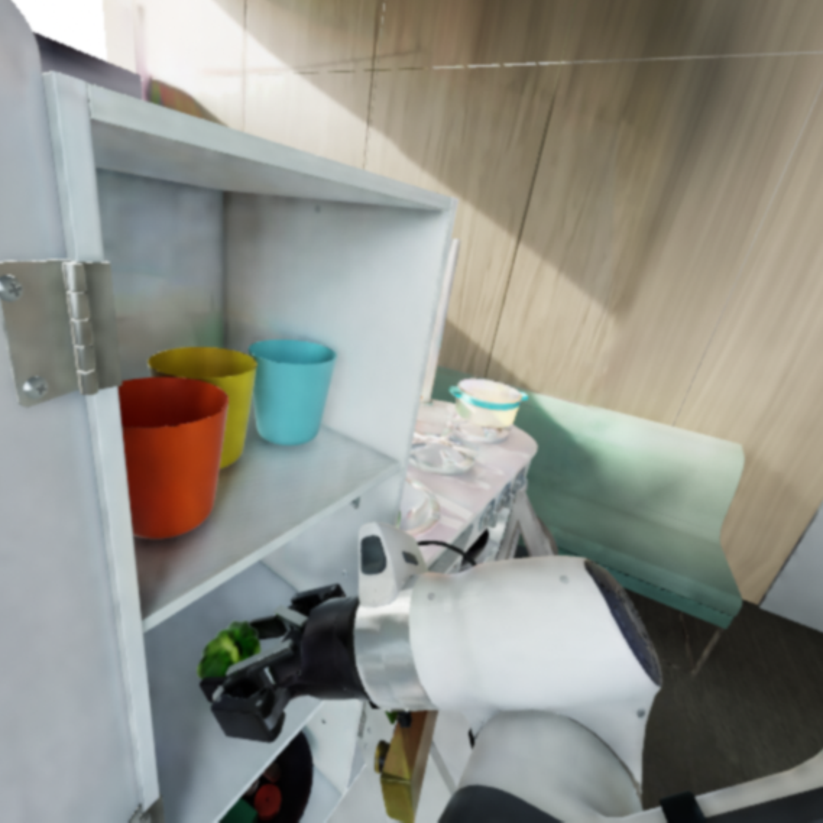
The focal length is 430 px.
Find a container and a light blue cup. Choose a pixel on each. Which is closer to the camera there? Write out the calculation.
Container: at (469, 401), depth ~ 81.9 cm
Light blue cup: at (300, 366), depth ~ 34.7 cm
Depths: 34.7 < 81.9
Closer to the camera: light blue cup
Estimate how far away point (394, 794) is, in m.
0.296
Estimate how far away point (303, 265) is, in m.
0.409
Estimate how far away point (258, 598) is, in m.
0.525
